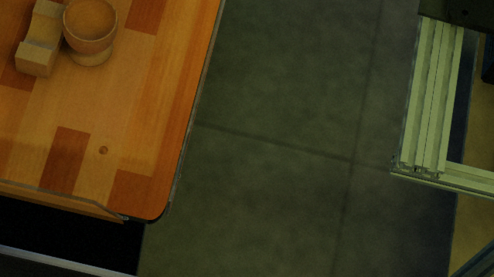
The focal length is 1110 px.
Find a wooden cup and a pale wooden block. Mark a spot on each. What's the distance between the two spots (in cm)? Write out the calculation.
Wooden cup: at (87, 48), depth ≈ 95.1 cm
Pale wooden block: at (43, 27), depth ≈ 98.1 cm
Gap across the image ≈ 4.9 cm
Depth gap = 98.1 − 95.1 = 3.0 cm
Straight-line distance = √(gap across the image² + depth gap²) = √(4.9² + 3.0²) = 5.7 cm
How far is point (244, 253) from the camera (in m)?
1.497
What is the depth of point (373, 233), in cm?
154.7
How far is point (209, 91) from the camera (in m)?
1.593
